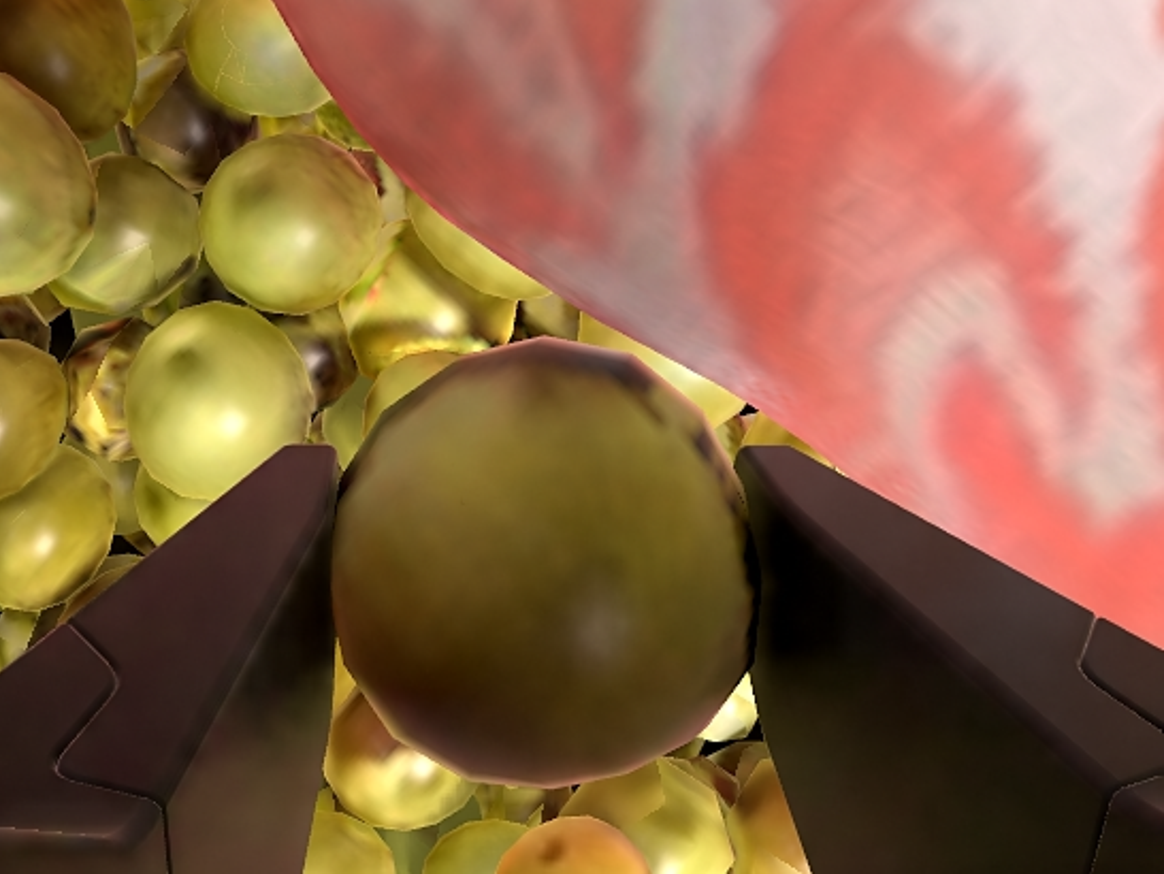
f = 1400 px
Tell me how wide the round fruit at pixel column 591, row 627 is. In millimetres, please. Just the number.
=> 30
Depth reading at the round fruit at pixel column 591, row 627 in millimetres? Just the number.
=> 89
